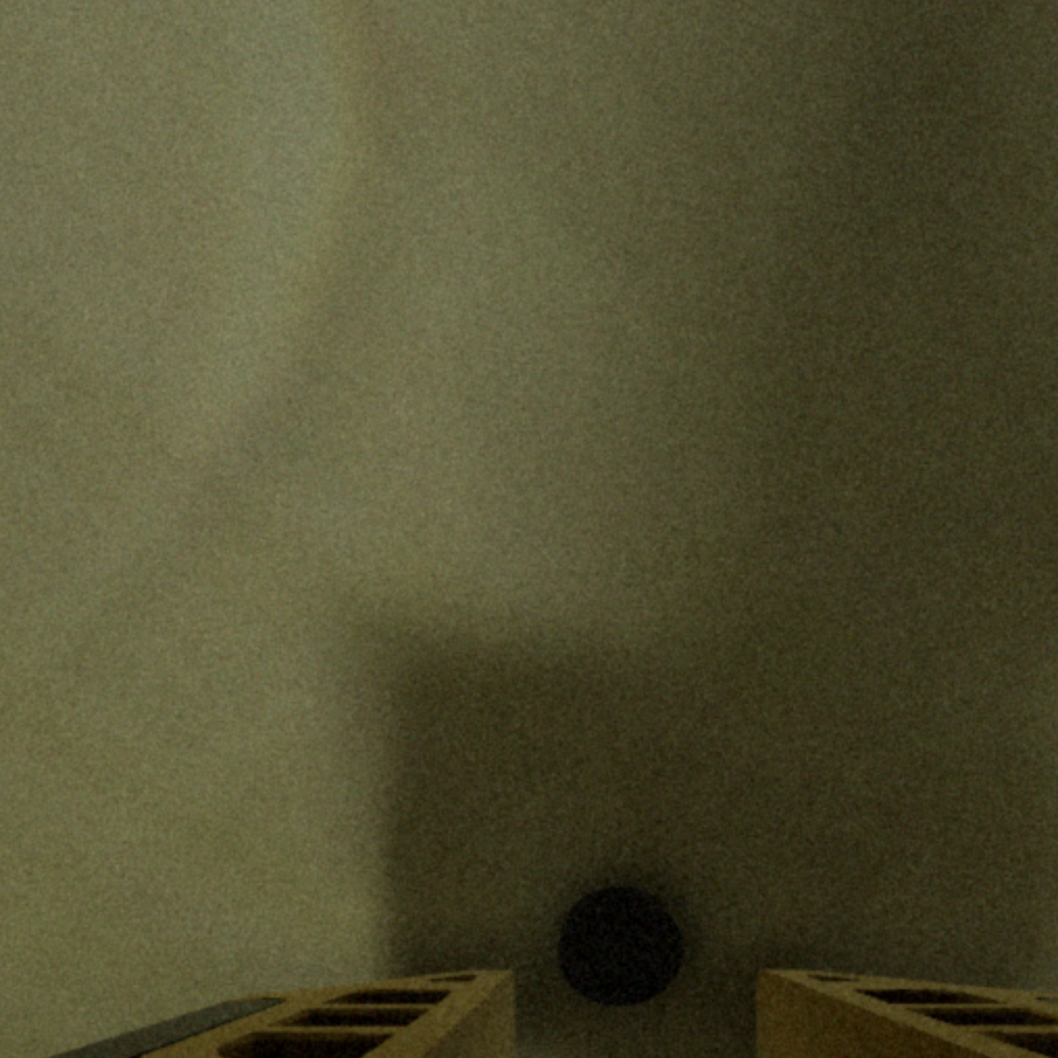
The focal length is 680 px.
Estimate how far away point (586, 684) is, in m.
0.098
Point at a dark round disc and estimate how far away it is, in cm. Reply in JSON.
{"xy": [623, 925], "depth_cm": 10.2}
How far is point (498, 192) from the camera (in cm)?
8.5
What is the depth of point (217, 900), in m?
0.105
